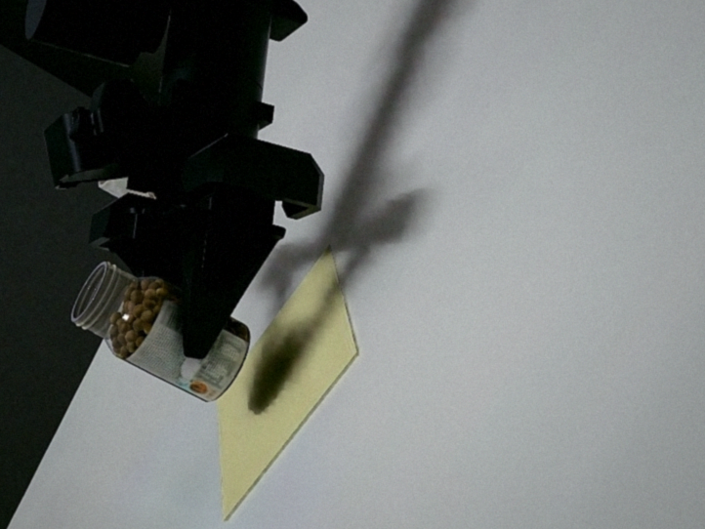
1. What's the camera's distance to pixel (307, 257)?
~28 inches
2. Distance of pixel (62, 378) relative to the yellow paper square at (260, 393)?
~70 inches
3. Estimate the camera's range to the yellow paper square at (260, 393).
~26 inches
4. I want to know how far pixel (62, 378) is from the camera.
~93 inches
